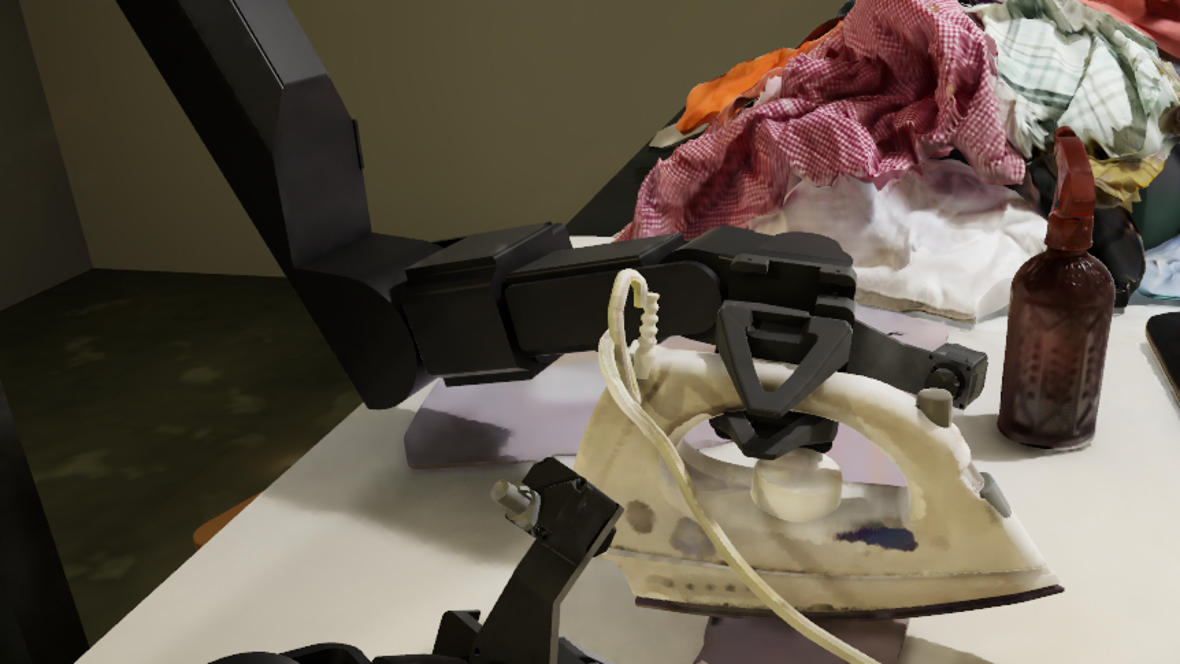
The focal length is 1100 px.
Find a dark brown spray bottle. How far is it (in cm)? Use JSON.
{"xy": [1057, 345], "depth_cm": 76.1}
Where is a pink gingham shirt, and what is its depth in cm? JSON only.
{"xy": [853, 85], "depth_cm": 108.1}
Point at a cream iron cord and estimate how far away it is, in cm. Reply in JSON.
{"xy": [613, 374], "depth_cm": 48.7}
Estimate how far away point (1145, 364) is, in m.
0.938
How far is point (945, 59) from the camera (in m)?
0.974
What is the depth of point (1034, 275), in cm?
75.9
